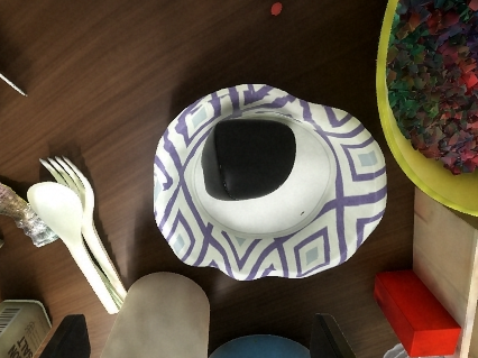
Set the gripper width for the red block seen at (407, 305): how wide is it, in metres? 0.039 m
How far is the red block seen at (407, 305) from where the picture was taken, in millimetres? 215 mm
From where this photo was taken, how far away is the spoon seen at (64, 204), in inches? 9.0 in
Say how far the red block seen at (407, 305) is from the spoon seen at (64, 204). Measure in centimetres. 27.3 cm
